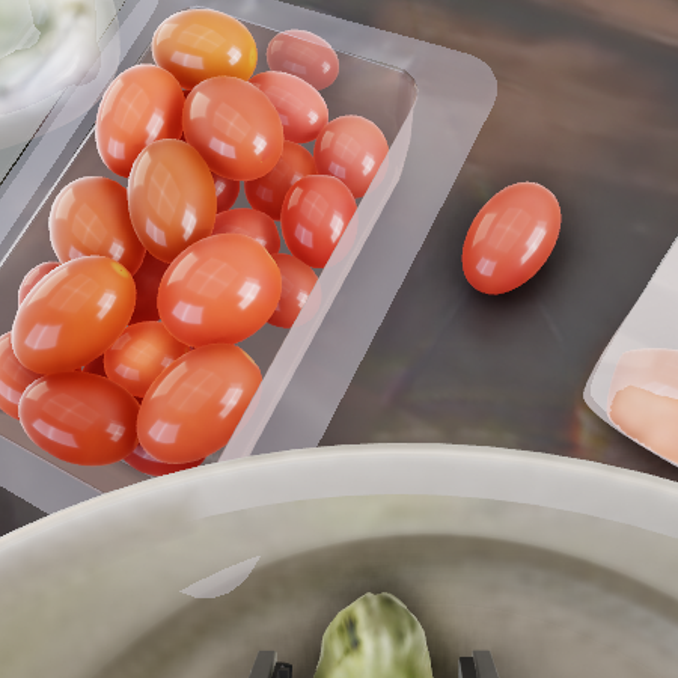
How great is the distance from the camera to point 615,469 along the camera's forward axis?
0.326ft

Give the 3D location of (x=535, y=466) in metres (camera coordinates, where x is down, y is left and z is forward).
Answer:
(0.017, -0.026, 0.101)

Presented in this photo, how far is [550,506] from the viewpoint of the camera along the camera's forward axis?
10.2 cm

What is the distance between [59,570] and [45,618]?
0.028 meters

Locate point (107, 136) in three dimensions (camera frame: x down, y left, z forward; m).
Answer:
(-0.054, 0.061, 0.209)

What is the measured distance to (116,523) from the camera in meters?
0.110

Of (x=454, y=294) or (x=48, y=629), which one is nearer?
(x=48, y=629)

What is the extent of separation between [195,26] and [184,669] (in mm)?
167

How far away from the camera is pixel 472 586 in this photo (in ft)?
0.630

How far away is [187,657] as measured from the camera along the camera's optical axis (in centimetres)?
20.0

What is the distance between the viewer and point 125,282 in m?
0.192

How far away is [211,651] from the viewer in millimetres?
200

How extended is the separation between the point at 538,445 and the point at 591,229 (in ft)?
0.211

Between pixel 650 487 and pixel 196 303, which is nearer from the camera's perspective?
pixel 650 487

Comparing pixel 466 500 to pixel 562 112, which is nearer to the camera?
pixel 466 500

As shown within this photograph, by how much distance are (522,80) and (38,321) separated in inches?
6.20

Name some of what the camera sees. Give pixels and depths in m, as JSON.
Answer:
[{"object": "orange-red cherry tomato", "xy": [205, 381], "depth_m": 0.183}, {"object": "green lettuce", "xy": [50, 8], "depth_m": 0.225}, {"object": "broccoli floret", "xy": [365, 669], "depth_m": 0.169}]

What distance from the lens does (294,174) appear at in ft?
0.720
